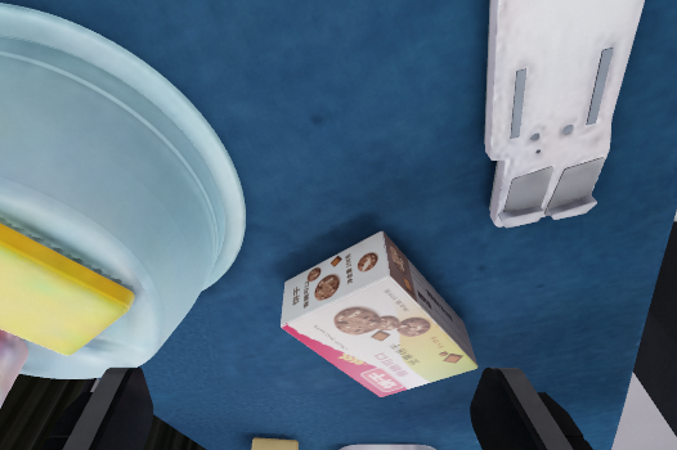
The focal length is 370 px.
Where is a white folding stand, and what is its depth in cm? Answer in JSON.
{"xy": [555, 32], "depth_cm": 17.5}
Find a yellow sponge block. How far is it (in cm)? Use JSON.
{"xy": [64, 301], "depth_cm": 17.8}
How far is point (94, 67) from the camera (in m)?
0.206
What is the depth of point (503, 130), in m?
0.208
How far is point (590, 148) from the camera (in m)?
0.213
